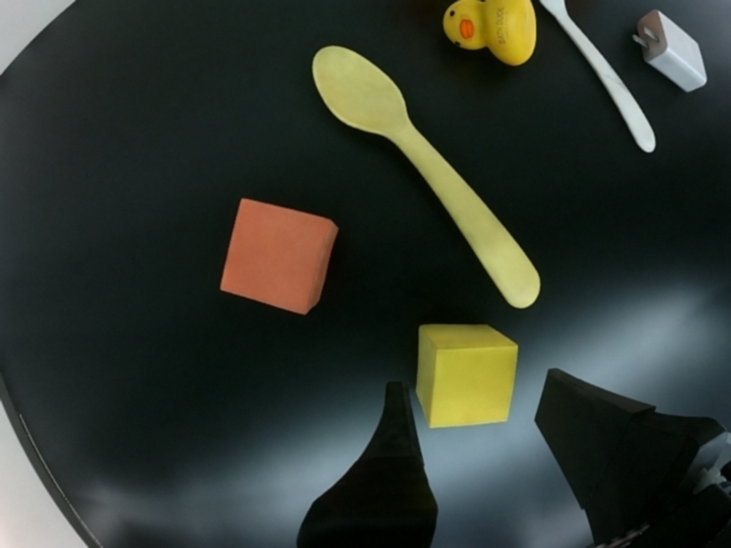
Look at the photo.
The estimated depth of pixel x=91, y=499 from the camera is 0.160 metres.
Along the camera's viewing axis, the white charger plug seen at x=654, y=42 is 0.123 metres out.
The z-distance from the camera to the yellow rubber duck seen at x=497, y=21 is 0.106 metres.
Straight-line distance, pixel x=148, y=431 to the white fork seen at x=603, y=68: 0.360 metres.
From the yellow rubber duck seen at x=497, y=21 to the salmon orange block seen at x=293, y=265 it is 0.137 metres.
